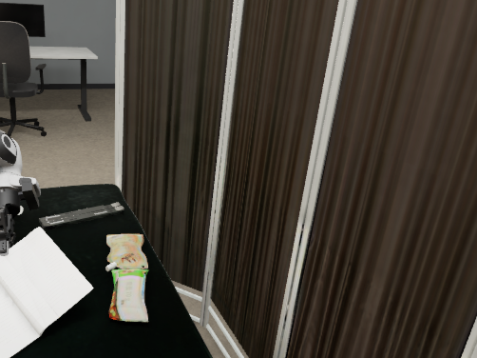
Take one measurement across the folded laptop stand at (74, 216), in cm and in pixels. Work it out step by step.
Real size ≈ 28.0 cm
Edge pixels: (40, 224), (123, 207)
Size in the image = √((123 − 40)² + (224 − 207)²) = 85 px
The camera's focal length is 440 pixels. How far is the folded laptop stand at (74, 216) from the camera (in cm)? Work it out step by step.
Distance = focal length × real size ÷ size in the image = 440 × 28.0 ÷ 85 = 144.9 cm
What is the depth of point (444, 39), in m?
0.866
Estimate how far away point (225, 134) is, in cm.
169.9
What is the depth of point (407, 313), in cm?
100.4
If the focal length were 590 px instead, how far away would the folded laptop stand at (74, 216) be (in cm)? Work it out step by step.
Distance = focal length × real size ÷ size in the image = 590 × 28.0 ÷ 85 = 194.4 cm
